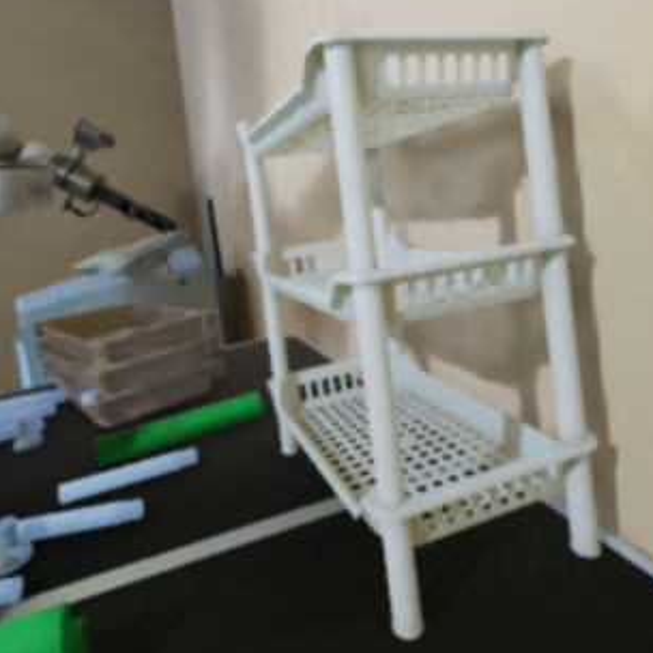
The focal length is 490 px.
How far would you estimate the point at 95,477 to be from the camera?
53.6 cm

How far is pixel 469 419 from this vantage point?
0.50 metres

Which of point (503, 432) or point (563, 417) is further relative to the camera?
point (503, 432)

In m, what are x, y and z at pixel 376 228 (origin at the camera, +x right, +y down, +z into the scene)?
(0.058, -0.125, 0.565)

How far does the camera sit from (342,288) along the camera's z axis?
1.042ft

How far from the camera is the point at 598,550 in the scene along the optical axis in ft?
1.28

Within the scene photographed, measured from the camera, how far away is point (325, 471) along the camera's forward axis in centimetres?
41.0

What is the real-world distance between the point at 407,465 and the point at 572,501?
0.393ft

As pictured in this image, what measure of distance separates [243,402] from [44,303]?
36.96 inches

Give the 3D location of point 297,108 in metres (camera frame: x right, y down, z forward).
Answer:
(-0.021, -0.162, 0.325)

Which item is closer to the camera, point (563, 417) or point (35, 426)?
point (563, 417)

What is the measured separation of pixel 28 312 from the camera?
129.9 centimetres

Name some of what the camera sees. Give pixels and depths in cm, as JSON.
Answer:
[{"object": "white basket", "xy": [280, 138], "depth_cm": 39.0}, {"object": "beige basket", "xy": [119, 381], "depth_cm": 69.0}]

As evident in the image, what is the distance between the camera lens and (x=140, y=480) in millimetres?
554

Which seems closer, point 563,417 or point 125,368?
point 563,417

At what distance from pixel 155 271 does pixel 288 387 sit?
3.237ft

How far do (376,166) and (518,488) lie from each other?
0.34 meters

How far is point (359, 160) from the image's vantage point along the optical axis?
0.27 meters
